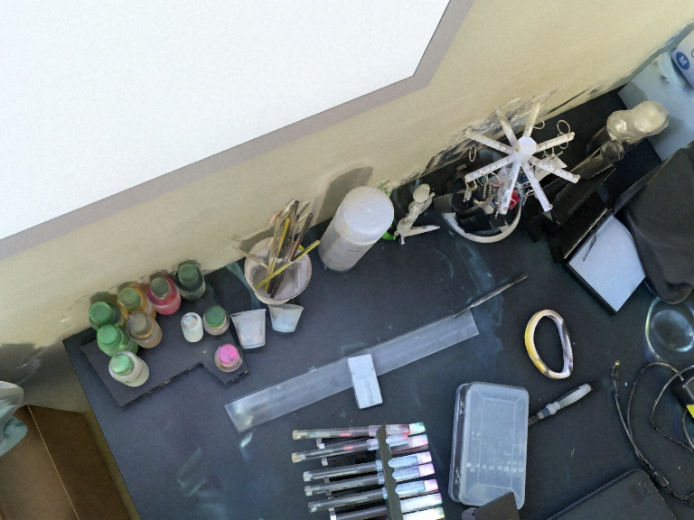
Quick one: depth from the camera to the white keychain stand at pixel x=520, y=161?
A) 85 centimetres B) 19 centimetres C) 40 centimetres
A
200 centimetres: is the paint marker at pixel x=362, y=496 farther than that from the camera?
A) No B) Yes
A
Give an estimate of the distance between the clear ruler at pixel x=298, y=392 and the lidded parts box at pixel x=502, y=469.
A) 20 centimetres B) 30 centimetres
B
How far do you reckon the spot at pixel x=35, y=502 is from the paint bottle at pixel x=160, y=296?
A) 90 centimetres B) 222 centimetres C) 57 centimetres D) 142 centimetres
C
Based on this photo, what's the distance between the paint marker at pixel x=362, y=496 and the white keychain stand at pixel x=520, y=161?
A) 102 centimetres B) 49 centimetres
B
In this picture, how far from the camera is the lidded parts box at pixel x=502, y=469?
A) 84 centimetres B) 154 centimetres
A
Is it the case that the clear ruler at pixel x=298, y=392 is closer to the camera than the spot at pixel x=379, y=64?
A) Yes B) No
B
